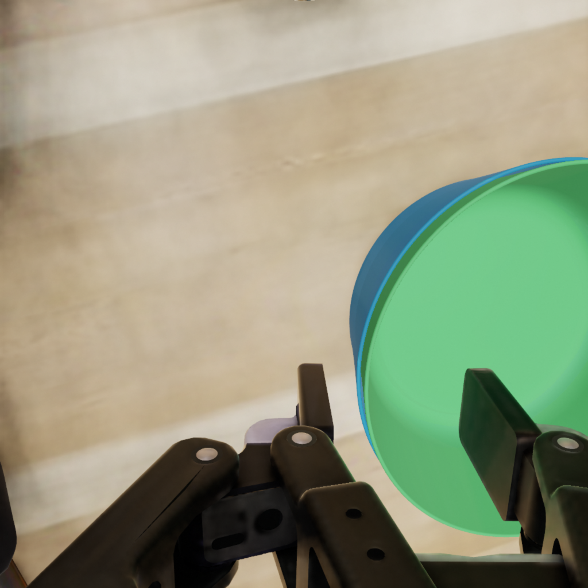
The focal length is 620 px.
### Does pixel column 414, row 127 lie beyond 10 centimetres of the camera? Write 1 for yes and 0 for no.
1

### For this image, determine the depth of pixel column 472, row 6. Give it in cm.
20.0 centimetres.

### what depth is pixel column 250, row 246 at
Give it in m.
0.210 metres.

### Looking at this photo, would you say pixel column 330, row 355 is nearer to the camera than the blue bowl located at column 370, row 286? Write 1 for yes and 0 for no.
0

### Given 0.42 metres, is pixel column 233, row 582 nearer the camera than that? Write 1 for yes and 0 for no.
1

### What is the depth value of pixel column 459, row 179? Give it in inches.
8.6 inches.

